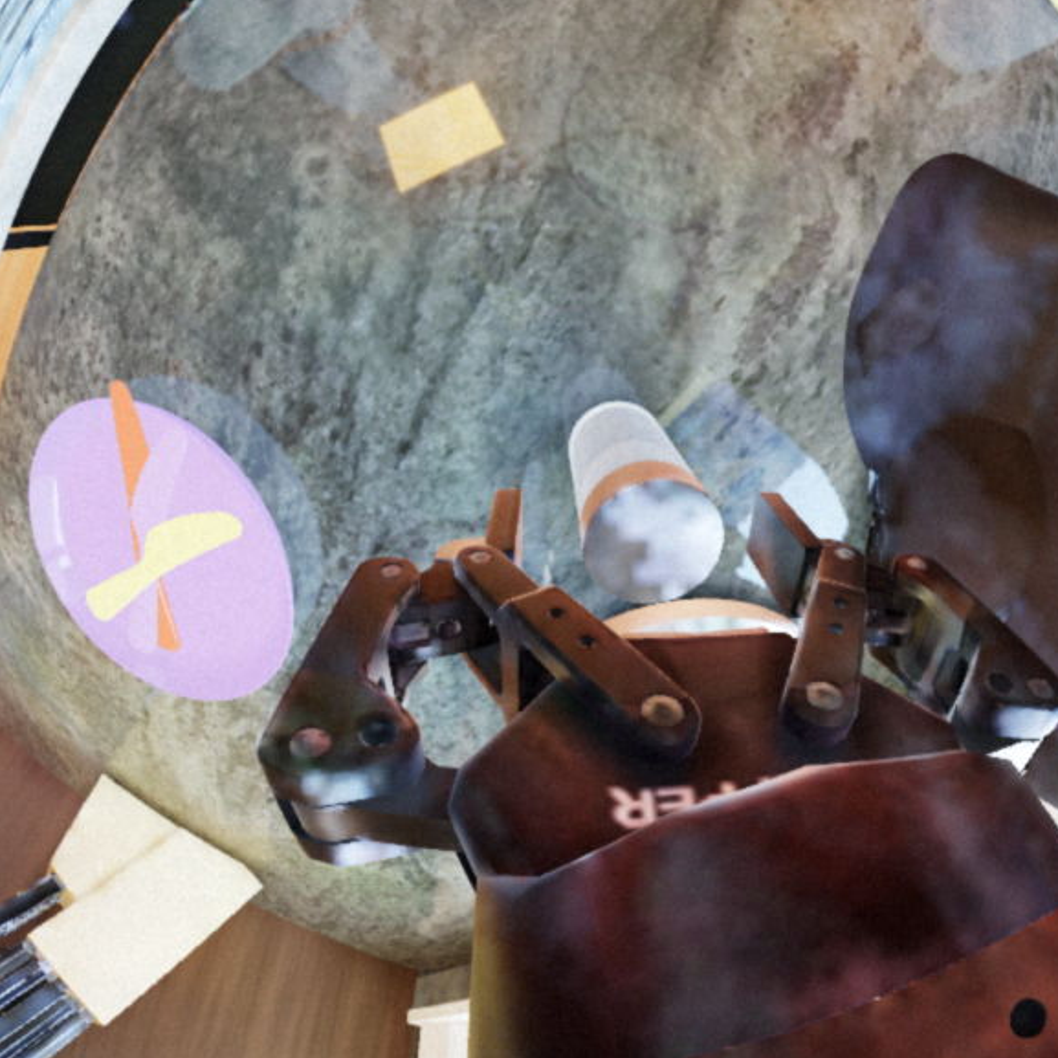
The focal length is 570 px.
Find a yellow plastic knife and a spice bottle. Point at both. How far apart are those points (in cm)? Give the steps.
Yellow plastic knife: at (222, 527), depth ≈ 21.4 cm
Spice bottle: at (607, 442), depth ≈ 19.6 cm
Gap across the image ≈ 16.5 cm
Depth gap = 21.4 − 19.6 = 1.8 cm
Straight-line distance = √(gap across the image² + depth gap²) = √(16.5² + 1.8²) = 16.6 cm
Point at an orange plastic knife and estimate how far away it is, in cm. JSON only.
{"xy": [118, 391], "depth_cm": 20.5}
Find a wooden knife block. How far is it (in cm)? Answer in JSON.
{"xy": [121, 914], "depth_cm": 26.0}
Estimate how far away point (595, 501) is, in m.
0.17
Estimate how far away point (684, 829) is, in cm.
3.9
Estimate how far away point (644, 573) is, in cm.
16.8
